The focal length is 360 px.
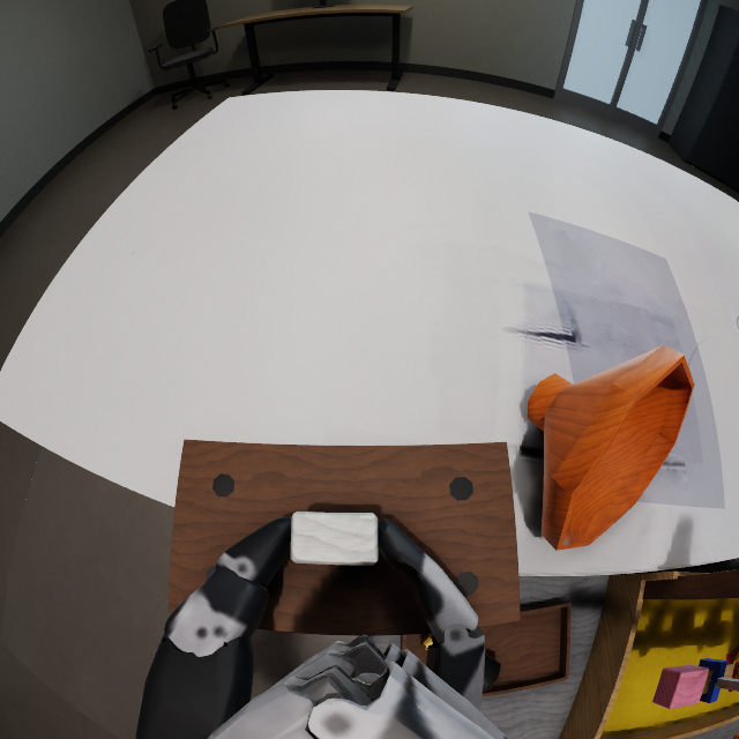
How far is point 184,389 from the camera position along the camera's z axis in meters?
0.234

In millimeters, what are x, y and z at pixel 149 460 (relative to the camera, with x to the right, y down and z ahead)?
(-149, 61, 208)

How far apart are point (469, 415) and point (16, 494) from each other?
1593 millimetres

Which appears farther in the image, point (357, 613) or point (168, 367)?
point (168, 367)

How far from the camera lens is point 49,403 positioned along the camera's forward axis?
0.746 feet

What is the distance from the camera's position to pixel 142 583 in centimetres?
76.0

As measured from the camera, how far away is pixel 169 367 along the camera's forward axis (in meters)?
0.243

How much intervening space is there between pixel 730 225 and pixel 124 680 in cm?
179.7

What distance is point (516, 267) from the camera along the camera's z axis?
287 mm

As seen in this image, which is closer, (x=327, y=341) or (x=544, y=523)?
(x=544, y=523)

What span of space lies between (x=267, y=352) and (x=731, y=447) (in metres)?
0.401

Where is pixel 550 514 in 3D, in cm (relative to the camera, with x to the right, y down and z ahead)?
(8.5, 6.8, 14.6)

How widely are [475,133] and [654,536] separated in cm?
51.5

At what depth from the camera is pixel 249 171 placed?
14.66 inches

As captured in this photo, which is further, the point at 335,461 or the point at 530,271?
the point at 530,271

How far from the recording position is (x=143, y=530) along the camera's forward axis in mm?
837

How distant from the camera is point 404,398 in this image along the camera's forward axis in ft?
0.753
